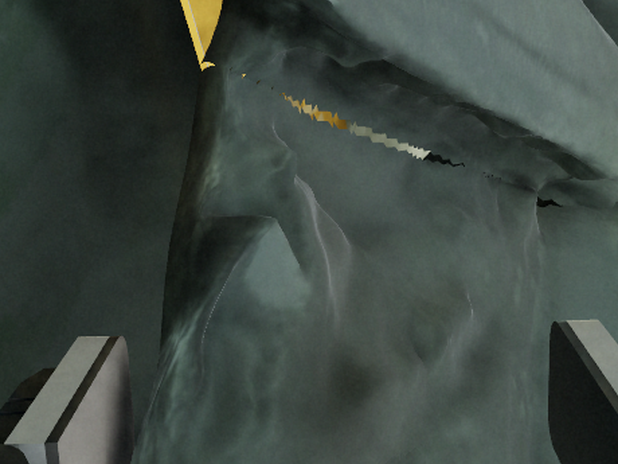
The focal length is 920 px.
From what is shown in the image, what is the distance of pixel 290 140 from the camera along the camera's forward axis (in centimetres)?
19.3

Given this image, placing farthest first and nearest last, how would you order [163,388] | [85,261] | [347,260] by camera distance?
[85,261] → [347,260] → [163,388]

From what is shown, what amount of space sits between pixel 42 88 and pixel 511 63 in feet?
0.36

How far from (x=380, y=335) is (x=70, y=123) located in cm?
8.9

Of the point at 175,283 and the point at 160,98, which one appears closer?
the point at 175,283

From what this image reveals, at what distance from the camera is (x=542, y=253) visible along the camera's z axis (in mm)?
294

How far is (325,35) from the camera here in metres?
0.17

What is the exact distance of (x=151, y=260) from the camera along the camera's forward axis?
0.26 meters

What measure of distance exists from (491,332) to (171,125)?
0.340 ft

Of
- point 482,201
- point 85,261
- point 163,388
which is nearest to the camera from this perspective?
point 163,388

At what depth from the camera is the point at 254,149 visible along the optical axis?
0.17 m

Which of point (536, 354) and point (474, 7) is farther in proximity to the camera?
point (536, 354)

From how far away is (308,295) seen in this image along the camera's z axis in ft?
0.52

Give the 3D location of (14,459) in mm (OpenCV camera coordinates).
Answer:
(-34, 26, 109)

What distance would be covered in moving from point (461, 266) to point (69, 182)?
10.1 centimetres

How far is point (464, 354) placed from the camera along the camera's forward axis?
9.25 inches

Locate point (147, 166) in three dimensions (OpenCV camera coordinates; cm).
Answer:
(-4.3, -1.8, 24.5)

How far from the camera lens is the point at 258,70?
0.17m

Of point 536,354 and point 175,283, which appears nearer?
point 175,283

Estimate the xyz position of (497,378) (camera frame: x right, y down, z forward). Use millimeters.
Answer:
(50, 38, 242)

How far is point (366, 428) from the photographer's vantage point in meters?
0.18

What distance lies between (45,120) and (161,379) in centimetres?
9.4
